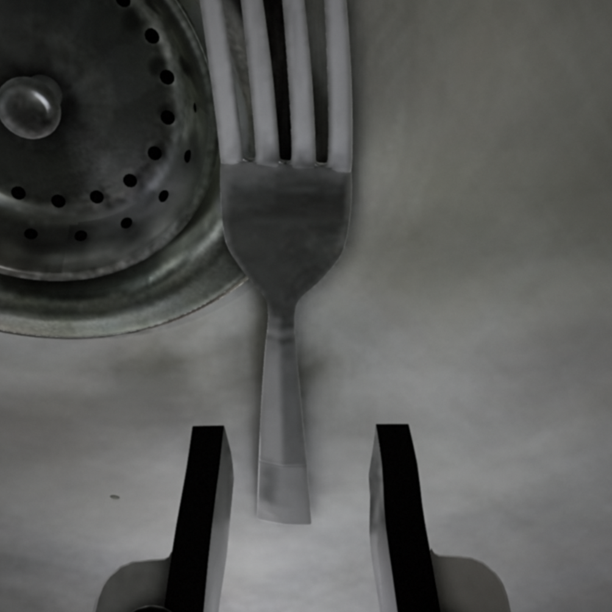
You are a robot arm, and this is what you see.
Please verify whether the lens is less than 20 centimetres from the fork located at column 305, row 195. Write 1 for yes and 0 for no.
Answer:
1
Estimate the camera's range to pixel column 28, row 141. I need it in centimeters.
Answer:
Approximately 13.6 centimetres.
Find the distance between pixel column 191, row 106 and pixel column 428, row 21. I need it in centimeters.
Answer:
Approximately 6.3 centimetres.
